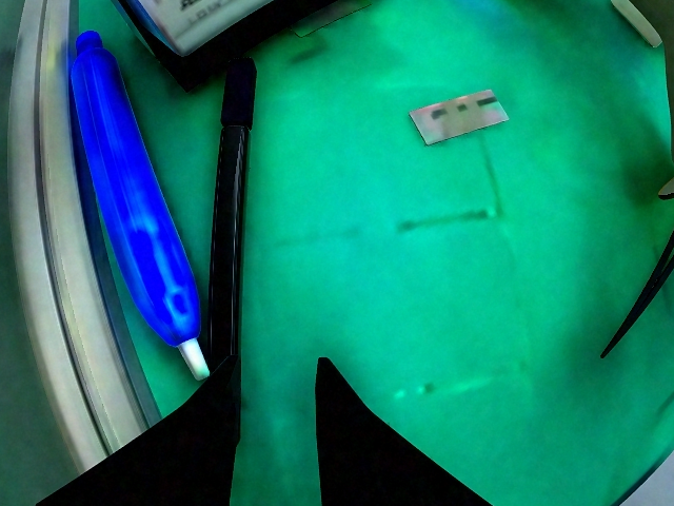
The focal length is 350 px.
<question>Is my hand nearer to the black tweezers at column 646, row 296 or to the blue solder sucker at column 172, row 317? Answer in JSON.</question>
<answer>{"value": "blue solder sucker"}</answer>
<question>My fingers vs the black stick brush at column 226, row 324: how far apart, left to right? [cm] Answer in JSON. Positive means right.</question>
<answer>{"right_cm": -2.0}</answer>
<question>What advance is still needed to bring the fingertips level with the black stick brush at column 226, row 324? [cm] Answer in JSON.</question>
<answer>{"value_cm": 2.5}</answer>
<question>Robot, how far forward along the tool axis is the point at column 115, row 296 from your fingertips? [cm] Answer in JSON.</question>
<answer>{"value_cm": 3.3}</answer>
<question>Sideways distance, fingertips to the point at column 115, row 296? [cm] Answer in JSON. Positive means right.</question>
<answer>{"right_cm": -6.9}</answer>
